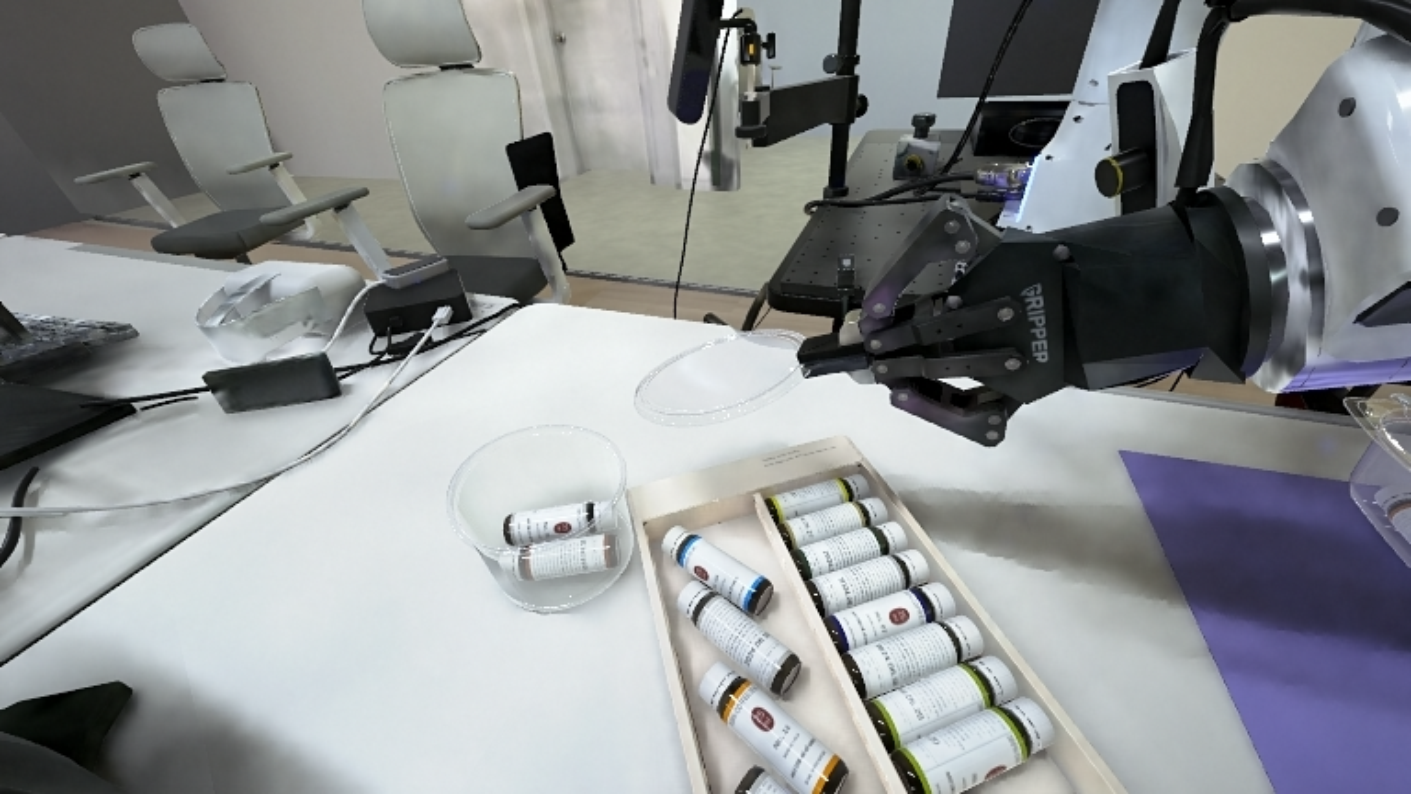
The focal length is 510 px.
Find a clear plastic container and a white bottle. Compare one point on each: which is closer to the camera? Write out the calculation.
Clear plastic container: at (537, 478), depth ≈ 38.8 cm
White bottle: at (950, 703), depth ≈ 25.3 cm
Depths: 25.3 < 38.8
Answer: white bottle
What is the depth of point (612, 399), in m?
0.525
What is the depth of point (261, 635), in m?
0.335
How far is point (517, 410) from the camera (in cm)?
52.0
